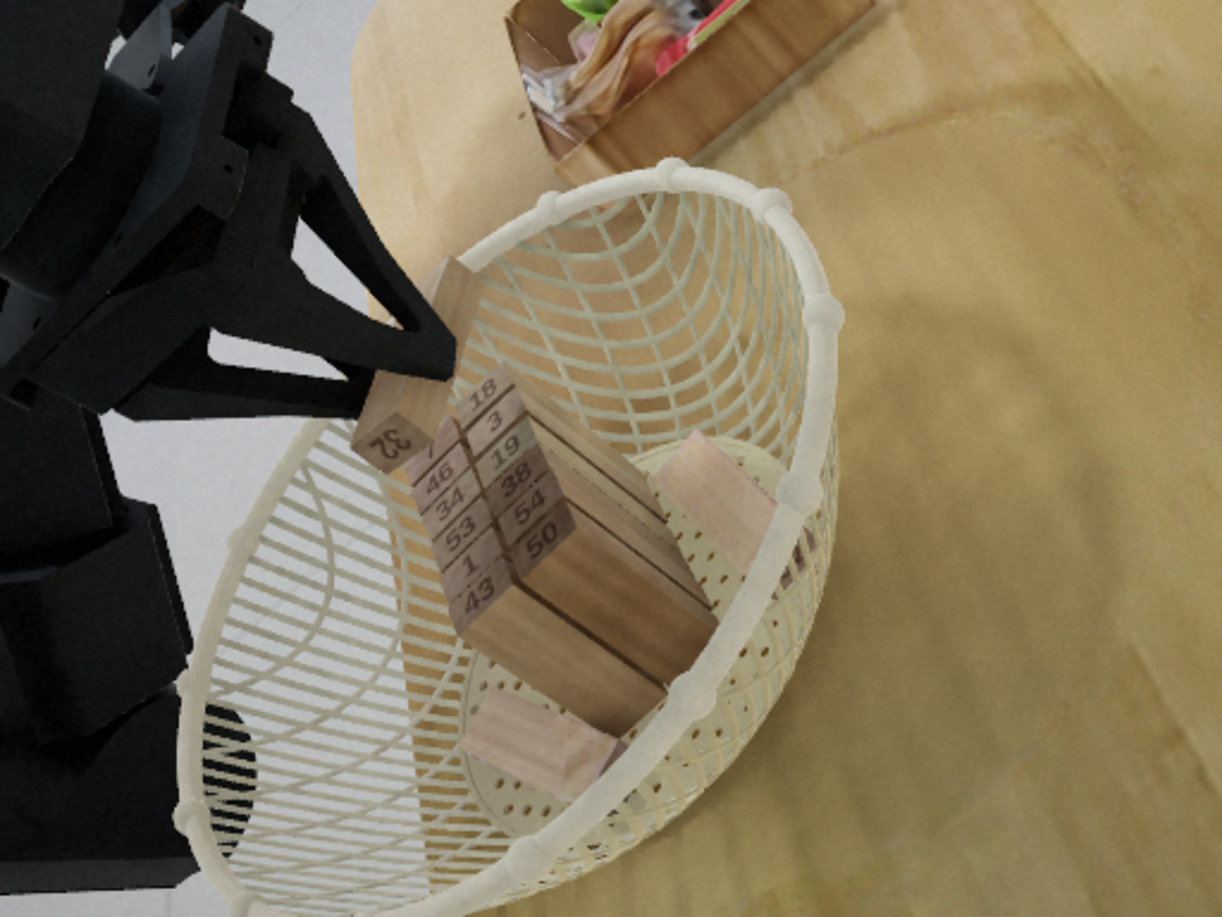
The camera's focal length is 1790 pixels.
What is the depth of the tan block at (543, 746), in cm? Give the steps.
True size: about 2.2 cm
Edge pixels: (525, 783), (560, 714)
Apparent size = sqrt((560 - 525)^2 + (783 - 714)^2) = 77 px
Depth = focal length * true size / apparent size = 1790 * 2.2 / 77 = 51.1 cm
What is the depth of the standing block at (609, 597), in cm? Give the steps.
True size: about 2.4 cm
Edge pixels: (587, 628), (639, 558)
Apparent size = sqrt((639 - 587)^2 + (628 - 558)^2) = 87 px
Depth = focal length * true size / apparent size = 1790 * 2.4 / 87 = 49.4 cm
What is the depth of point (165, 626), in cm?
78.3
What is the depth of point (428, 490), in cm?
53.1
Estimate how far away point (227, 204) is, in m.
0.402
